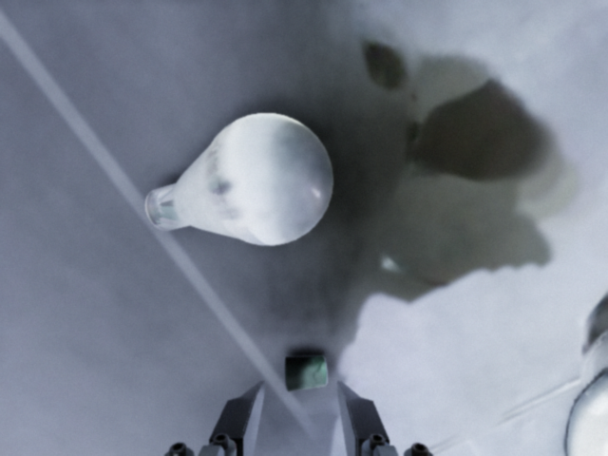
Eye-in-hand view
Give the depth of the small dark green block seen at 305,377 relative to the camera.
around 179 mm

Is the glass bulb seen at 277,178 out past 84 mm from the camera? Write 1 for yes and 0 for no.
1

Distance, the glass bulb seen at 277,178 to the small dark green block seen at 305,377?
around 125 mm

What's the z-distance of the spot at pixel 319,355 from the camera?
around 188 mm

